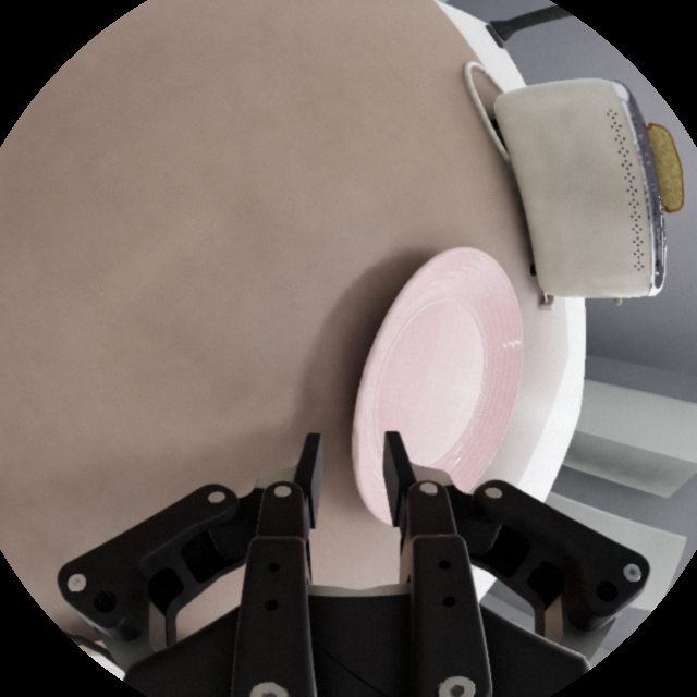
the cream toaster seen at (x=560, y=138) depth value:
16.0 cm
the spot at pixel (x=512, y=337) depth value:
22.2 cm
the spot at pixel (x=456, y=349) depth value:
19.6 cm
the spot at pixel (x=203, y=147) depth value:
8.6 cm
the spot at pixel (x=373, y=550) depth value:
19.0 cm
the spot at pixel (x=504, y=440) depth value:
31.3 cm
